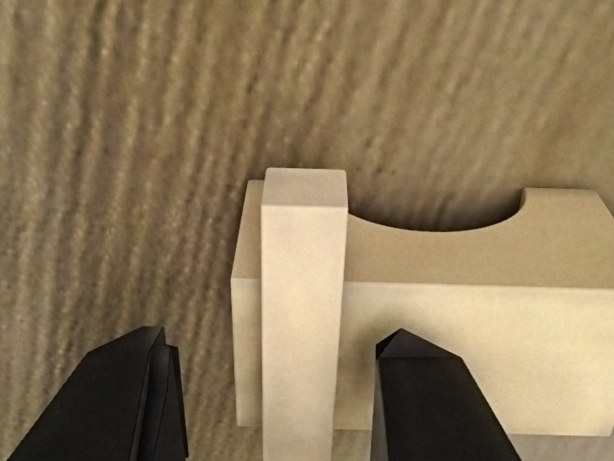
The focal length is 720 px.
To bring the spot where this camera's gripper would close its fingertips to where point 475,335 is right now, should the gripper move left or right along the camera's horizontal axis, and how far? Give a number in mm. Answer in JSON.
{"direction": "right", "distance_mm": 29}

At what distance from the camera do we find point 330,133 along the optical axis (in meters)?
0.12

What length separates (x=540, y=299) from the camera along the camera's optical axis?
102mm

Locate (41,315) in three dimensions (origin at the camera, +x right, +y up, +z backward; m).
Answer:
(-0.052, -0.017, -0.143)

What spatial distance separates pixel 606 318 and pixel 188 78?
0.07 metres

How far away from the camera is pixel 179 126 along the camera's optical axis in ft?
0.40

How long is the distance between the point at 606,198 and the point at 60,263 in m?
0.10

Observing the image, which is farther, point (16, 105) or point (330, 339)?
point (16, 105)

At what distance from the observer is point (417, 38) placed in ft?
0.37

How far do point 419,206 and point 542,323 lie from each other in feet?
0.11

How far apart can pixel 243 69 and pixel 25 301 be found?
0.07 meters

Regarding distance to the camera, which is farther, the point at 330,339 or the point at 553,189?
the point at 553,189

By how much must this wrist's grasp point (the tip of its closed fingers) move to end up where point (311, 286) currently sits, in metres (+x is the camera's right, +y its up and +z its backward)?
(0.005, 0.015, 0.017)

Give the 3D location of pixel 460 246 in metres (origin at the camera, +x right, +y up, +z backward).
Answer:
(0.023, -0.002, -0.109)

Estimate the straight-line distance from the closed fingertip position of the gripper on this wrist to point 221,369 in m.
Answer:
0.05

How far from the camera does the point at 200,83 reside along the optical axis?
0.12 metres

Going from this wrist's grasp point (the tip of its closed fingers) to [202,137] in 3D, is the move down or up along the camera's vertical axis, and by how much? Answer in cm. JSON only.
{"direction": "up", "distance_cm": 3.8}

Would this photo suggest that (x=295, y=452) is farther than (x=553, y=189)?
No

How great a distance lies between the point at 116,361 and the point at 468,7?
7.2cm

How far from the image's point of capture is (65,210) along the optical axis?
130 millimetres

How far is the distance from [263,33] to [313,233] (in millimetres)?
42

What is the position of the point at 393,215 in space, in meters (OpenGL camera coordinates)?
(0.015, 0.003, -0.129)

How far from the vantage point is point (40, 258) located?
13.5 centimetres

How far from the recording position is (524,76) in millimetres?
115

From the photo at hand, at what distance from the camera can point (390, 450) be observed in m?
0.08
